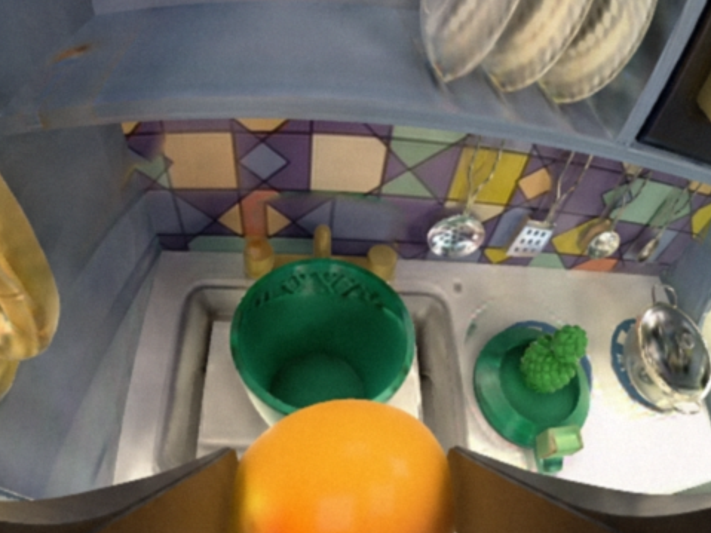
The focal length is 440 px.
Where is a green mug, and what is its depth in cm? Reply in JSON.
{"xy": [325, 354], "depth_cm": 32.5}
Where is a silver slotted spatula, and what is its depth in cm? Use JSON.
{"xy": [544, 230], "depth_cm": 32.5}
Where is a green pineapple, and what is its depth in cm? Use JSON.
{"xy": [560, 349], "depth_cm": 26.9}
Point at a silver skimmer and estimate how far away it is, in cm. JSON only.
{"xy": [463, 227], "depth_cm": 33.0}
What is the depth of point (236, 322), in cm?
22.7
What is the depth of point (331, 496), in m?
0.089
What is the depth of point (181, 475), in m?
0.075
